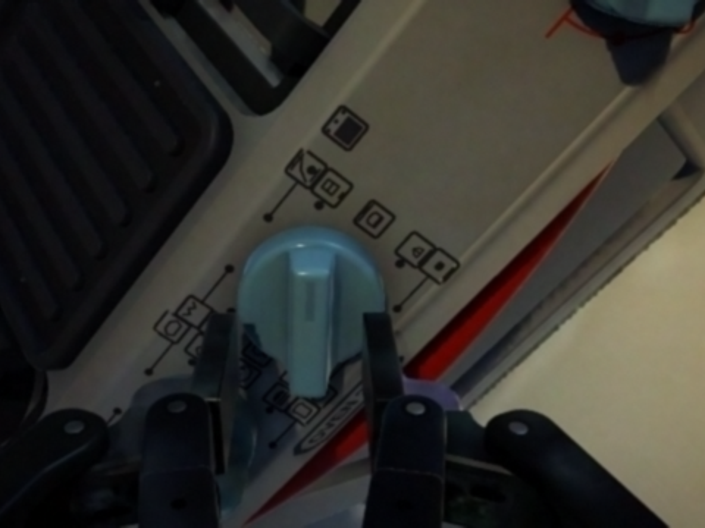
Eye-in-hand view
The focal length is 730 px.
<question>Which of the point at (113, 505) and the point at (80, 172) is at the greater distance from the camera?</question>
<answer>point at (80, 172)</answer>
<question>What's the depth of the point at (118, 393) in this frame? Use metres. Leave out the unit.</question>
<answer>0.218</answer>
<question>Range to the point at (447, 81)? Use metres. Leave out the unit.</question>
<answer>0.180</answer>
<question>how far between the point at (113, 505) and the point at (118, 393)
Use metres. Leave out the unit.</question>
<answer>0.085</answer>
